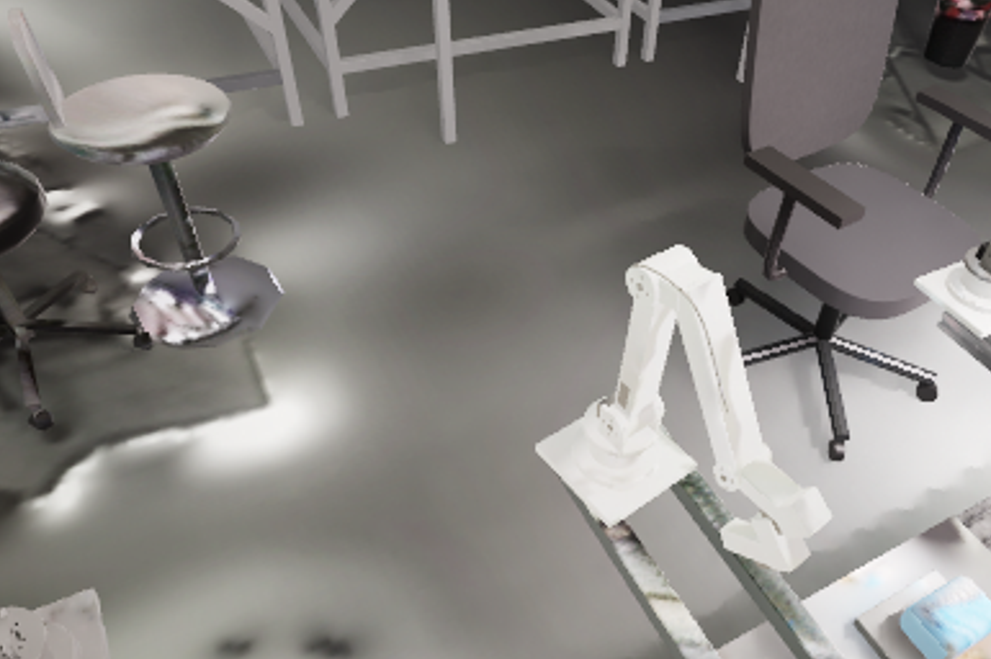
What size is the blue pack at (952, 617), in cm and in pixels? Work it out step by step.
Physical span ≈ 9.0 cm
Endpoints: (916, 644), (985, 594)
Apparent span = √((985 - 916)² + (644 - 594)²) = 85 px
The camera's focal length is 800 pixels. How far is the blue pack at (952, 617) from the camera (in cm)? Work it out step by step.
Distance = focal length · physical span / apparent span = 800 · 9.0 / 85 = 84.7 cm
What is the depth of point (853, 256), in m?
1.770
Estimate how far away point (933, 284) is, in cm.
117.8
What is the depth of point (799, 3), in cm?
162.9
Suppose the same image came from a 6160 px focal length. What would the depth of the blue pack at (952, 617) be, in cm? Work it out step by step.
Distance = focal length · physical span / apparent span = 6160 · 9.0 / 85 = 652.2 cm
